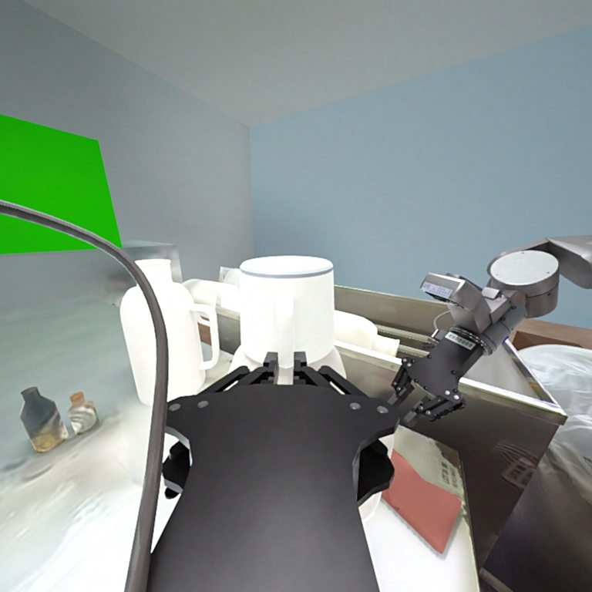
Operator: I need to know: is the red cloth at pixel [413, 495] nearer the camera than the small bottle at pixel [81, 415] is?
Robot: Yes.
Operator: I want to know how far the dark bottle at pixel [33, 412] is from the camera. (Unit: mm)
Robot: 312 mm.
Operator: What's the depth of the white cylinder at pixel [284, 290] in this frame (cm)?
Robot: 15.0 cm.
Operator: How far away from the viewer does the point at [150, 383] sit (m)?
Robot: 0.402 m.
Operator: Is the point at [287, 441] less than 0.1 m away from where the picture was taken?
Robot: Yes.
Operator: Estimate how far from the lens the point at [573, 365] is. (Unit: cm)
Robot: 63.8 cm.
